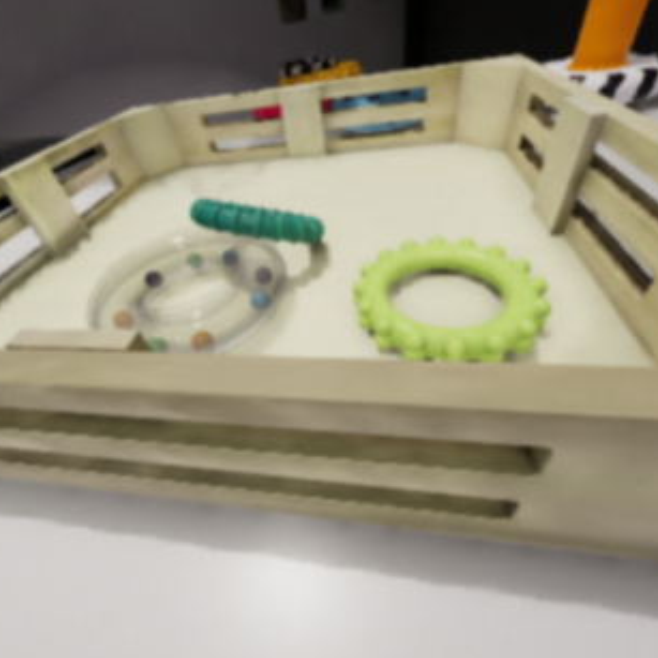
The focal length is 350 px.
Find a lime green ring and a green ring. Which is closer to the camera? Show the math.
Lime green ring: at (451, 341), depth ≈ 10.6 cm
Green ring: at (260, 228), depth ≈ 14.2 cm
Compare the depths: 10.6 < 14.2
Closer to the camera: lime green ring
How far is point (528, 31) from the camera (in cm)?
101.8
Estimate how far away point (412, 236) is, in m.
0.176
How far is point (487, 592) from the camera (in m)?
0.075
